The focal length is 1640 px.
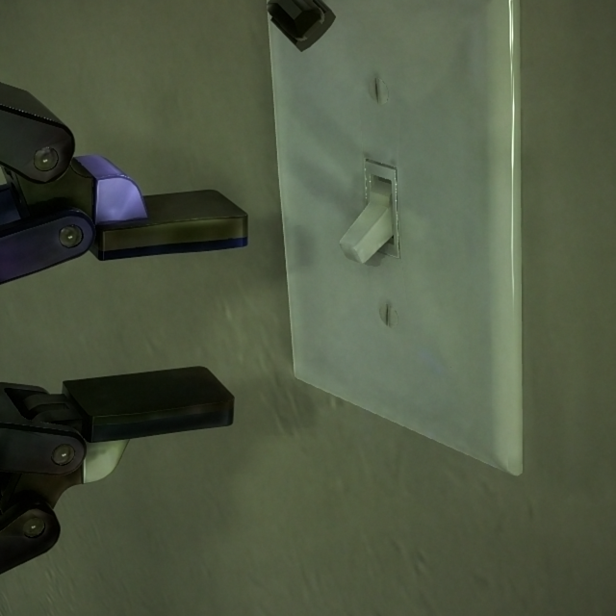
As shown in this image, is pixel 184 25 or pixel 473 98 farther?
pixel 184 25

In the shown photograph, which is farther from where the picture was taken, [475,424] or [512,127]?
[475,424]

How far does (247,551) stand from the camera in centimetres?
51.9

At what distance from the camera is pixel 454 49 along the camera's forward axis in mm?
370

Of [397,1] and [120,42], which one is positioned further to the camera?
[120,42]

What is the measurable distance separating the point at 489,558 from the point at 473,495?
1.8cm

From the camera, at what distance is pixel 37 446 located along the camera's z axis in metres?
0.374

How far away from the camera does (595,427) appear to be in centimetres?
38.7

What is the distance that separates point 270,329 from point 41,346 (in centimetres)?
13.3

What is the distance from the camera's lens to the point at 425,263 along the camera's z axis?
40.2cm

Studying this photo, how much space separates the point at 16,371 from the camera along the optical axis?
593 millimetres

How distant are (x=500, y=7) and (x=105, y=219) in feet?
0.325

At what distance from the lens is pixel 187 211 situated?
1.247 feet

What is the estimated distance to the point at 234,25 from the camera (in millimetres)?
434

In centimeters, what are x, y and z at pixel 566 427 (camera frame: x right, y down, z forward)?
(6.2, 2.9, 39.4)

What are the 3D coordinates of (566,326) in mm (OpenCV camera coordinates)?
(60, 4, 382)

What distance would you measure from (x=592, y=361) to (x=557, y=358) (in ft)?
0.034

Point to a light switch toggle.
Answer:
(368, 227)
